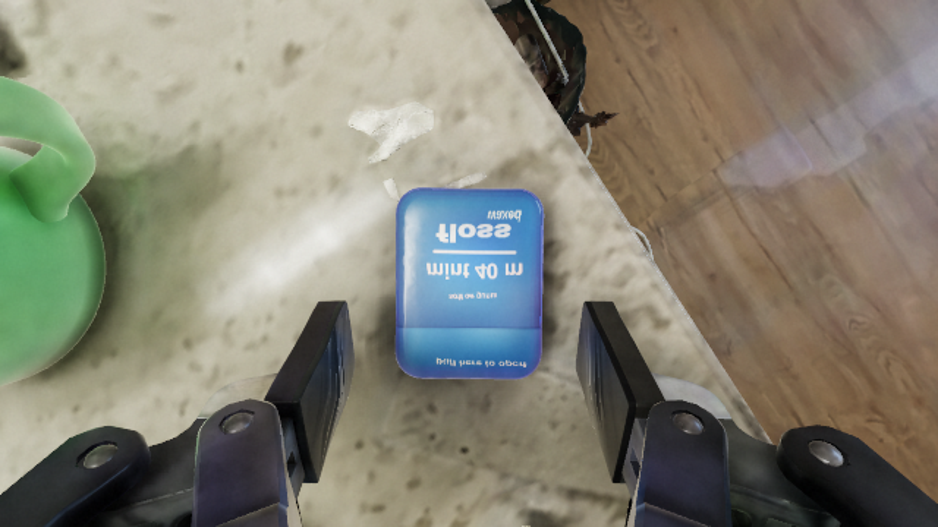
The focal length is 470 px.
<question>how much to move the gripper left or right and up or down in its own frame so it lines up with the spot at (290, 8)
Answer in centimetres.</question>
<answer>5.2 centimetres left; 7.7 centimetres up</answer>
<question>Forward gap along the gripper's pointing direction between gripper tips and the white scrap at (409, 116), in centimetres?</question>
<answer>About 3.5 centimetres</answer>
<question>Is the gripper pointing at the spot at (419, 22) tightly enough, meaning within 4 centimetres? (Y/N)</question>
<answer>N</answer>
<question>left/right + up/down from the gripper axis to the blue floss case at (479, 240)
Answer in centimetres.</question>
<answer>0.4 centimetres right; 2.1 centimetres up</answer>
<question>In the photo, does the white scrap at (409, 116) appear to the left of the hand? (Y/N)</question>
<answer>Y</answer>
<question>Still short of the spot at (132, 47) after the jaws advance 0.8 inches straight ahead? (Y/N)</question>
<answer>Y</answer>
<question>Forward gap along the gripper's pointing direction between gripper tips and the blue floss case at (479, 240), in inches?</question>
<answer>About 0.3 inches</answer>
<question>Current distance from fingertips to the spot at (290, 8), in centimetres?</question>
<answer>About 10.6 centimetres</answer>
